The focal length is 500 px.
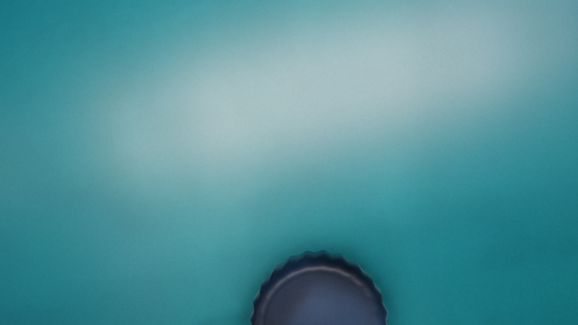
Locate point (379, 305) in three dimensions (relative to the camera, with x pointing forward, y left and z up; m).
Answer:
(0.114, -0.021, -0.033)

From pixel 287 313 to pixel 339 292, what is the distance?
0.042ft

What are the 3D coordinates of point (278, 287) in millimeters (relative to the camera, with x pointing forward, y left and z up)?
(114, 2, -29)

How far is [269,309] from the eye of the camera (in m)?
0.115

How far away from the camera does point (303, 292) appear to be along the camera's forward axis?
114 millimetres

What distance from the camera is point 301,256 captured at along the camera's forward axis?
0.119m

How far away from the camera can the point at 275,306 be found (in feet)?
0.377

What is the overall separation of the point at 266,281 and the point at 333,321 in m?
0.018

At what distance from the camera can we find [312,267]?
114 mm

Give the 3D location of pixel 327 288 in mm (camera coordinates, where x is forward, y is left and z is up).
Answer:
(114, -9, -29)

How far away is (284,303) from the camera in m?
0.115

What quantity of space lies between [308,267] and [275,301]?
0.011 m

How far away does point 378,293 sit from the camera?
11.5 cm

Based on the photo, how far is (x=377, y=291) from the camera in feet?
0.378

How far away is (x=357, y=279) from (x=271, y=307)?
21 mm

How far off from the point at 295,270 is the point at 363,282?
16 millimetres

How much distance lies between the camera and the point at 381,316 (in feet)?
0.371
